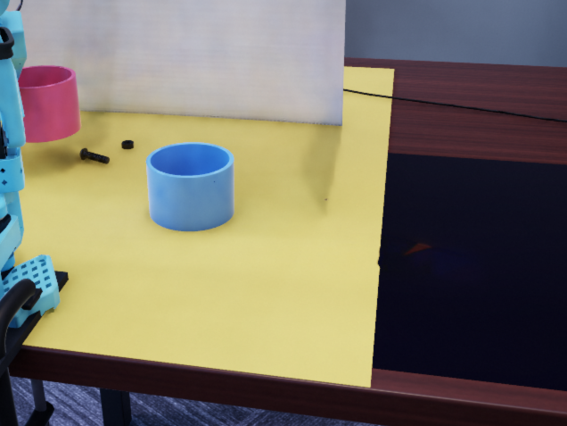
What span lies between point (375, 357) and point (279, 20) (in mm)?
478

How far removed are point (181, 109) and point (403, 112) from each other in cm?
27.6

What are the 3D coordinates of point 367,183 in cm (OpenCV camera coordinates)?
(8.5, -3.0, 81.3)

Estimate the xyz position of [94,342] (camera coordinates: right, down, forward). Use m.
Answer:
(-0.137, 0.094, 0.566)

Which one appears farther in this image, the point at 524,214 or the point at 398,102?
the point at 398,102

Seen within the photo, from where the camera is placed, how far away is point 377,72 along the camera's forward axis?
1.139 m

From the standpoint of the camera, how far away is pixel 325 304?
618 millimetres

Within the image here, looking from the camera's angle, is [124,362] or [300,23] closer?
[124,362]

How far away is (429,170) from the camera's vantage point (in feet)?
2.771

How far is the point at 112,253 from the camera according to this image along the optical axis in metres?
0.679

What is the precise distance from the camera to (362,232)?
0.721m

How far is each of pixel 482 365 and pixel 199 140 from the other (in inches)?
18.21

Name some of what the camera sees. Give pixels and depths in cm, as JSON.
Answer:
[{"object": "round blue container", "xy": [207, 196], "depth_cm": 70.3}]

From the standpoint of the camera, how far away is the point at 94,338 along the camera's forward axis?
22.46 inches

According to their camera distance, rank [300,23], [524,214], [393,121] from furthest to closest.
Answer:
[393,121]
[300,23]
[524,214]

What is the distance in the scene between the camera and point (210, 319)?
1.954 feet

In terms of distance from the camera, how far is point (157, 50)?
94.3 centimetres

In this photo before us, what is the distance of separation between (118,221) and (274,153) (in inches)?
8.61
